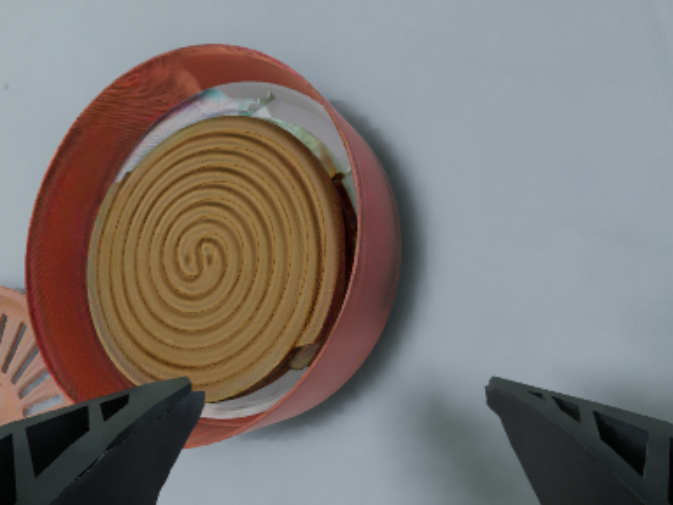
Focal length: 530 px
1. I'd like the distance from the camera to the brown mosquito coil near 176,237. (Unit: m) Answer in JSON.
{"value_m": 0.223}
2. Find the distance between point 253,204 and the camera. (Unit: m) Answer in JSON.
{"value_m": 0.211}
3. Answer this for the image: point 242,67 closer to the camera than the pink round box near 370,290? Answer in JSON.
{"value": false}
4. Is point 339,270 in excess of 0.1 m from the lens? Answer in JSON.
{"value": true}
